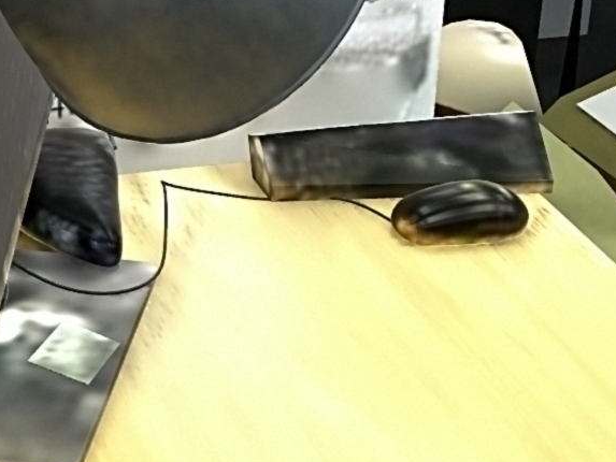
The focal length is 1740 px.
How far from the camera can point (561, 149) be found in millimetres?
2131

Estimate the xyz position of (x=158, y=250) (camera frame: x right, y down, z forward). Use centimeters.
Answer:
(-10.9, 1.5, 128.2)

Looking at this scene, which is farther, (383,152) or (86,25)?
(383,152)

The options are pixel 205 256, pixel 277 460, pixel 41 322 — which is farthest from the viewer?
pixel 205 256

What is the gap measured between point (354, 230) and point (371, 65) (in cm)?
32.1

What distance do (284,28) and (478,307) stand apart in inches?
26.30

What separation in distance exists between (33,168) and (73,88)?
528mm

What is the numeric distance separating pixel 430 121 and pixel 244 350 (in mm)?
333

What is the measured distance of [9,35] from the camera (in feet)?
3.455

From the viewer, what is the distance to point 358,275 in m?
1.266

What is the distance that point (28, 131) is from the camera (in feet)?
3.661

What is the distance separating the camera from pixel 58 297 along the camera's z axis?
1200 millimetres

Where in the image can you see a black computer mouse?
(481, 221)

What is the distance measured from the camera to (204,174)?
1403 mm

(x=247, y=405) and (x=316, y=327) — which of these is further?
(x=316, y=327)

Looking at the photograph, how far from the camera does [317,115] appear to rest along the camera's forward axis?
63.36 inches

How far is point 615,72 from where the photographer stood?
1830 mm

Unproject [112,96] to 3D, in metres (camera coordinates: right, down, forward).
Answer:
(-0.068, -0.047, 0.608)
